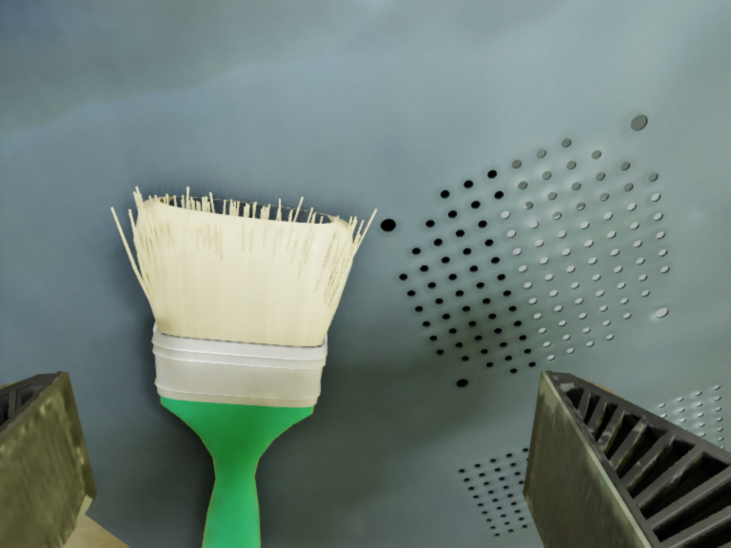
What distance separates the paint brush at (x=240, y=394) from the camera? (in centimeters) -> About 17 cm
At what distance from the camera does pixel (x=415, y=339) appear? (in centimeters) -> About 18 cm
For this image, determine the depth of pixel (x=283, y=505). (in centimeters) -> About 23 cm
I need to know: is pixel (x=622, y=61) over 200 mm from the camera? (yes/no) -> No
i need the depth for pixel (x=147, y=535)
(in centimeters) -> About 24 cm
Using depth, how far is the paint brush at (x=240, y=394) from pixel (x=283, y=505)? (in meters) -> About 0.09 m
